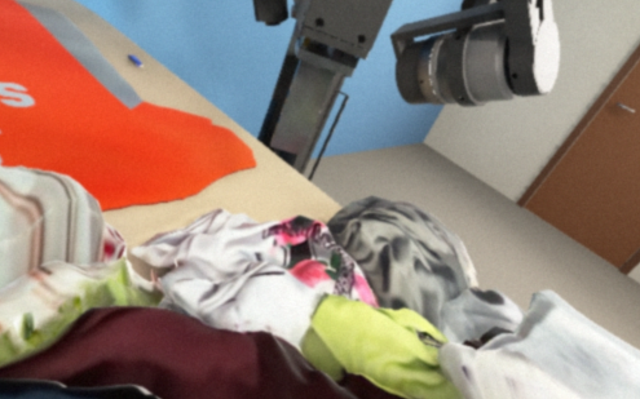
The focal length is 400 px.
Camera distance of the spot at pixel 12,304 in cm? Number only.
17.8

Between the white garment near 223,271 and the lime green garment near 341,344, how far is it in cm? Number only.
10.4

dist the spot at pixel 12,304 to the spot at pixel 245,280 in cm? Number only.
12.2

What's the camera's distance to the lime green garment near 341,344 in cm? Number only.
26.4

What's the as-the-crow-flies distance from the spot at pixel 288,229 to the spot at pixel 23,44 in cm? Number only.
49.5

